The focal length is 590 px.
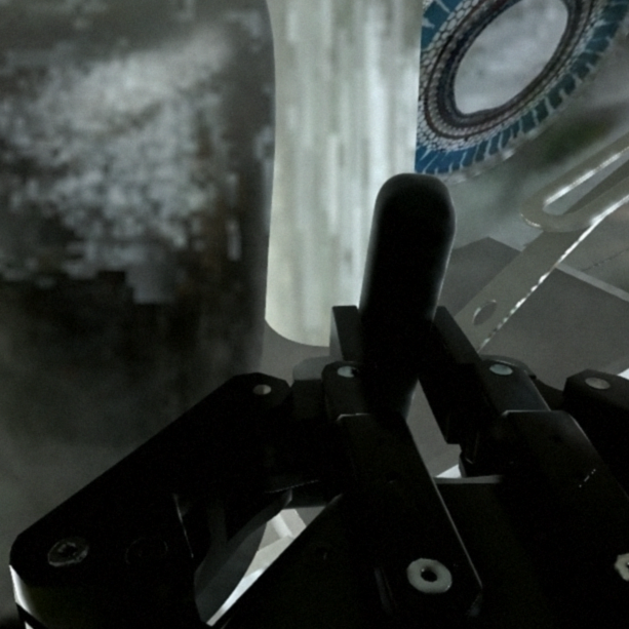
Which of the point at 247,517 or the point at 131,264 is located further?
the point at 247,517

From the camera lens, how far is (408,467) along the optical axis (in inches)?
3.45

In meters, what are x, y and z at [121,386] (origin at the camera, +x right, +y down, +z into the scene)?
(-0.034, 0.013, 0.105)

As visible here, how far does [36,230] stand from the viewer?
78mm

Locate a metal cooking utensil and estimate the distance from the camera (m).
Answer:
[537,252], 0.266 m

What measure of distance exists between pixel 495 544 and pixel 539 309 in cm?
79.9

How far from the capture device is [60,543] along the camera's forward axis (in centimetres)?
7.8

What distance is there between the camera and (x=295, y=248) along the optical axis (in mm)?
420

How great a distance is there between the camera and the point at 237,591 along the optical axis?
0.54 meters

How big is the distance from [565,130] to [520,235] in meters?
0.19

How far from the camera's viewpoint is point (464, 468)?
130 millimetres

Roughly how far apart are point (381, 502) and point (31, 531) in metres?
0.05

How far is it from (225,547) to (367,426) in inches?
1.43

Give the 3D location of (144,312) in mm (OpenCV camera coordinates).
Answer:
(-28, 0, 99)

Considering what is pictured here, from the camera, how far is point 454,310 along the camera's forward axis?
0.85 m

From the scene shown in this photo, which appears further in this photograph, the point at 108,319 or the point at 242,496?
the point at 242,496

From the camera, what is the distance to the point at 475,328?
0.26 metres

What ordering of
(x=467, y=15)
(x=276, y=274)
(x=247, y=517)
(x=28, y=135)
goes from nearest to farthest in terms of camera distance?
1. (x=28, y=135)
2. (x=247, y=517)
3. (x=276, y=274)
4. (x=467, y=15)
